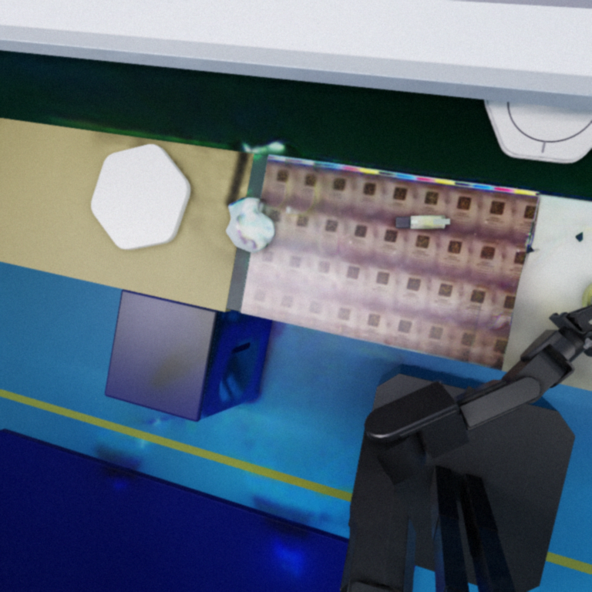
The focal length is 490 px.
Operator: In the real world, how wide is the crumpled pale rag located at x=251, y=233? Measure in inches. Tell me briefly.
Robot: The crumpled pale rag located at x=251, y=233 measures 4.0 in across.
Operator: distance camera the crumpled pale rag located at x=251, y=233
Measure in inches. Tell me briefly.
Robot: The depth of the crumpled pale rag located at x=251, y=233 is 43.7 in.
